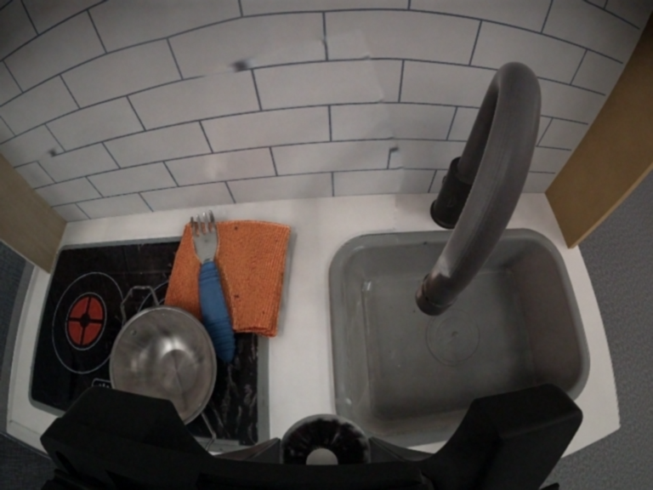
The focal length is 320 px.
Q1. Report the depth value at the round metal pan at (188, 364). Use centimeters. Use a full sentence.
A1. From where the picture was taken, the round metal pan at (188, 364) is about 22.8 cm away.

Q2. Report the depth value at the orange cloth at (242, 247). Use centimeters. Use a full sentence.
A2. From where the picture was taken, the orange cloth at (242, 247) is about 27.1 cm away.

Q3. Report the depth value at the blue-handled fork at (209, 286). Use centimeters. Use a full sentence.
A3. From where the picture was taken, the blue-handled fork at (209, 286) is about 24.1 cm away.

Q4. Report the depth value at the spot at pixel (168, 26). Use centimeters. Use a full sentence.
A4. From where the picture was taken, the spot at pixel (168, 26) is about 14.5 cm away.

